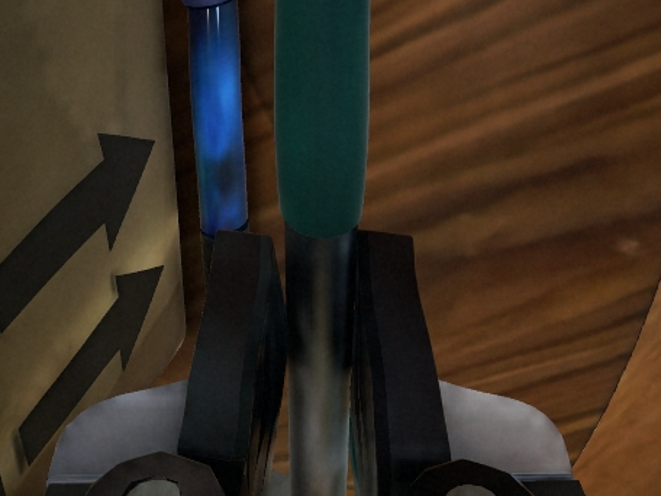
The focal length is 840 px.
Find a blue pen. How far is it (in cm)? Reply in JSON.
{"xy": [221, 25], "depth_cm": 17.0}
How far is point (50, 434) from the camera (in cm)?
16.3
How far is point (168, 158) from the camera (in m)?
0.20
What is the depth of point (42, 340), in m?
0.15
